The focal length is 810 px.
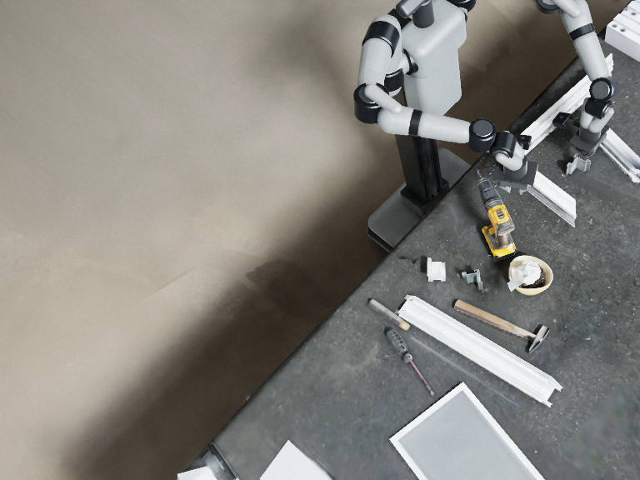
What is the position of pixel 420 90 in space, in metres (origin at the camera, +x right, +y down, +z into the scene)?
(0.294, -0.438, 2.366)

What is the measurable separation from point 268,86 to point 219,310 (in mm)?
1182

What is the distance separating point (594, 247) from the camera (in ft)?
7.504

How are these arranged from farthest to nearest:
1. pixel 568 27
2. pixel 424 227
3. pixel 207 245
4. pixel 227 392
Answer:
1. pixel 207 245
2. pixel 227 392
3. pixel 424 227
4. pixel 568 27

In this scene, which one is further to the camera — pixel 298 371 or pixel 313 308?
pixel 313 308

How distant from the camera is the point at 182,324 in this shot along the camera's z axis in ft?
11.399

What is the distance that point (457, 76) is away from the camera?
245.7 cm

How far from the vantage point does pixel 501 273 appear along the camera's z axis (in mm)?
2312

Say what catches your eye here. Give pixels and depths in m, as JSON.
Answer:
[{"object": "long white profile", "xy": [451, 335], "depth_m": 2.243}, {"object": "wooden handled hammer", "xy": [482, 316], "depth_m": 2.245}, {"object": "yellow cordless drill", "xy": [496, 236], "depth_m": 2.258}, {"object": "grey handled screwdriver", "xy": [398, 342], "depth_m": 2.248}]

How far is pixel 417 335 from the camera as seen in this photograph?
228.2cm

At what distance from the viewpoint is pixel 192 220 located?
12.157 ft

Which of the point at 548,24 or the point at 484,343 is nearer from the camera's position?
the point at 484,343

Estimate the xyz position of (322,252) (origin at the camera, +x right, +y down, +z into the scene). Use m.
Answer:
(0.009, 0.056, 3.488)

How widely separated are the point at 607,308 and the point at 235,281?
174.7cm

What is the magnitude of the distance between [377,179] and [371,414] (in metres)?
1.577

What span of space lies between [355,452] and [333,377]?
0.222 metres

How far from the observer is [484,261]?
2.340m

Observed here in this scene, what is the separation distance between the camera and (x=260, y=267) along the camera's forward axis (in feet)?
11.551
